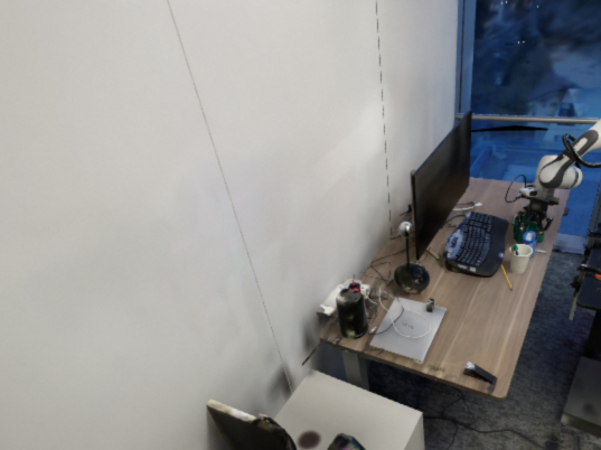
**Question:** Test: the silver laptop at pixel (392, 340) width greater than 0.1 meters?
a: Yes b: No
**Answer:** a

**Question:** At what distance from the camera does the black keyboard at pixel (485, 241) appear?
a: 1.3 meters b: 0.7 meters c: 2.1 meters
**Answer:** c

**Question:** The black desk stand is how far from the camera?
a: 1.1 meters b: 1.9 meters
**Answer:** b

